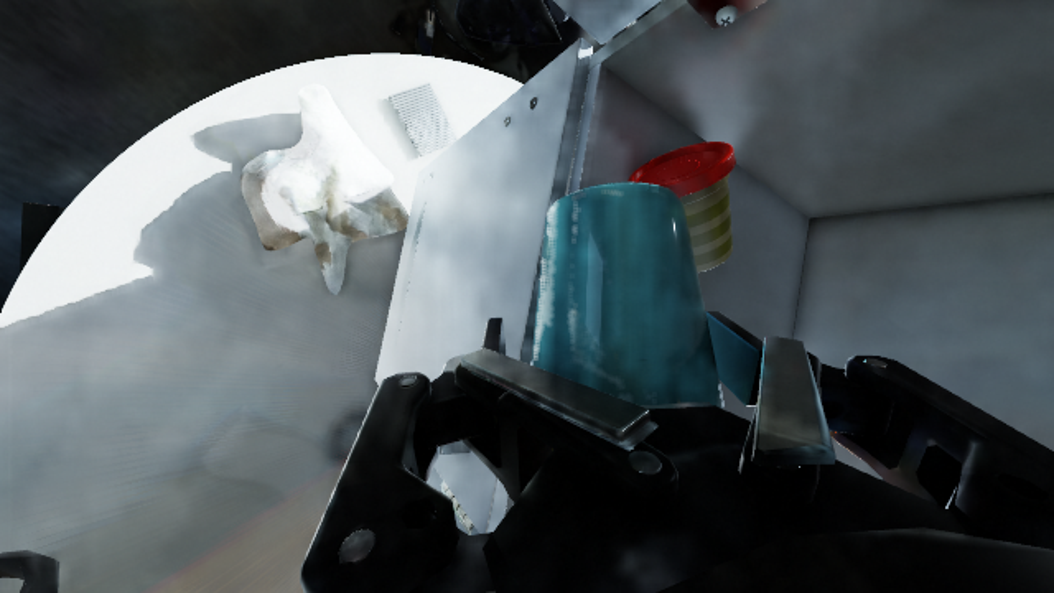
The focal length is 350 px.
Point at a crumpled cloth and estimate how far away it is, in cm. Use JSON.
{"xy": [353, 190], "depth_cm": 39.1}
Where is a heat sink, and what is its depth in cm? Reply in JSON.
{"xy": [433, 124], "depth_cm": 49.0}
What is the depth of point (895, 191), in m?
0.254
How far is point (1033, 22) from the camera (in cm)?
12.4
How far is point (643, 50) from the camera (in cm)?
16.8
